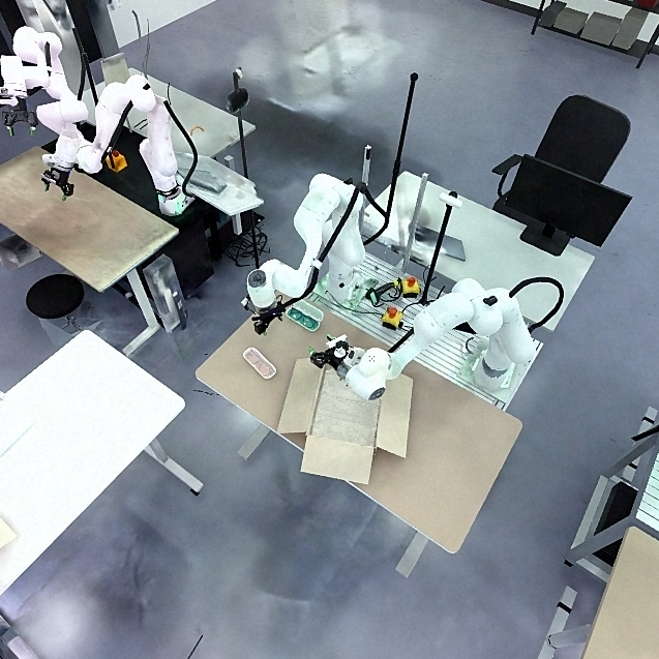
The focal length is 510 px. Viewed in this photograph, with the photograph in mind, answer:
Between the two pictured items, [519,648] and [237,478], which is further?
[237,478]

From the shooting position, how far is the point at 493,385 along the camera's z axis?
2204mm

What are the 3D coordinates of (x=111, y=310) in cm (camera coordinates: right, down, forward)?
(-144.5, -12.3, 336.9)

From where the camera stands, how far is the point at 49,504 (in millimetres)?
1760

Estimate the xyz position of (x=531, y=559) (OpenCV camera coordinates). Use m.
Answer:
(1.008, 1.147, 2.544)

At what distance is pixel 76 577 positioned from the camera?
243.3cm

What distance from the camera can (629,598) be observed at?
173.0cm

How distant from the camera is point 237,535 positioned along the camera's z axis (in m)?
2.568

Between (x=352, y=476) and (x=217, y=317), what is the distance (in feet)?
6.147

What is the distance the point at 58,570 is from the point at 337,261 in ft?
6.549

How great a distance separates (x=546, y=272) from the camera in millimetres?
2672

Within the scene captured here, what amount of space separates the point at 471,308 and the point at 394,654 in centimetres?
165.3

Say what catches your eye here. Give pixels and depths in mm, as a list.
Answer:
- brown cardboard box (338,454): 1809 mm
- pink glasses case (266,372): 2052 mm

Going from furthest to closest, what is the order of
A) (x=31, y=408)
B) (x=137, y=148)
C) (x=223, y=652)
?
1. (x=137, y=148)
2. (x=223, y=652)
3. (x=31, y=408)

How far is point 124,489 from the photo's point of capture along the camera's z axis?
2684 millimetres

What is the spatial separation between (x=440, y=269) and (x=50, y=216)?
82.18 inches

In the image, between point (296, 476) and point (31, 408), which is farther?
point (296, 476)

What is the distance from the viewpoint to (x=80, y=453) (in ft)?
6.134
